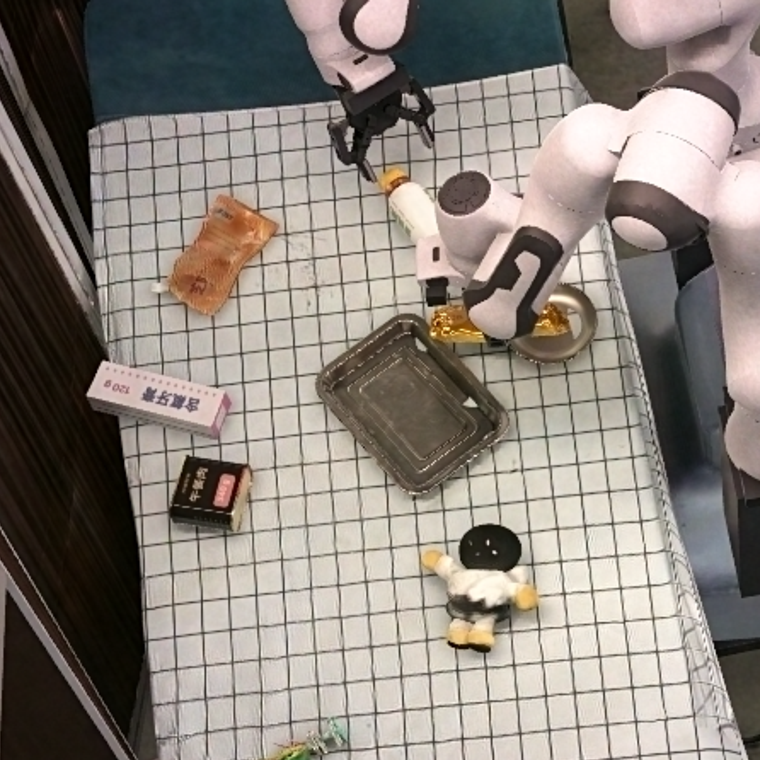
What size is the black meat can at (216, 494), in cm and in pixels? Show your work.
Actual size ≈ 9.8 cm
Edges: (175, 488), (247, 499)
Size in pixels = sqrt((247 - 175)^2 + (499 - 488)^2) = 73 px
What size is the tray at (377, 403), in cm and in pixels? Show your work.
Actual size ≈ 18.1 cm
Edges: (362, 446), (461, 360)
Size in pixels = sqrt((461 - 362)^2 + (446 - 360)^2) = 131 px
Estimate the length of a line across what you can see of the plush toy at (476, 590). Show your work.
Actual size ≈ 10.9 cm
Edges: (448, 600), (527, 573)
Size in pixels = sqrt((527 - 448)^2 + (600 - 573)^2) = 83 px
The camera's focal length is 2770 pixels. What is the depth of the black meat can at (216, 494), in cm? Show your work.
Distance = focal length * actual size / size in pixels = 2770 * 9.8 / 73 = 371.9 cm
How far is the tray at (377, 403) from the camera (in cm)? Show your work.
Distance = focal length * actual size / size in pixels = 2770 * 18.1 / 131 = 382.7 cm
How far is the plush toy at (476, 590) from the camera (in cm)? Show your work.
Distance = focal length * actual size / size in pixels = 2770 * 10.9 / 83 = 363.8 cm
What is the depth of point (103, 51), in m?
4.068
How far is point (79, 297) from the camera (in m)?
3.912
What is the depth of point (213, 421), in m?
3.726
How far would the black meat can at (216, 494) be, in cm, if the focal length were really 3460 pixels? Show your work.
Distance = focal length * actual size / size in pixels = 3460 * 9.8 / 73 = 464.5 cm
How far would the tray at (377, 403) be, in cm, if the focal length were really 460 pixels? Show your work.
Distance = focal length * actual size / size in pixels = 460 * 18.1 / 131 = 63.6 cm
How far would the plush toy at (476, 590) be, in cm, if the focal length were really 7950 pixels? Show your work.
Distance = focal length * actual size / size in pixels = 7950 * 10.9 / 83 = 1044.0 cm
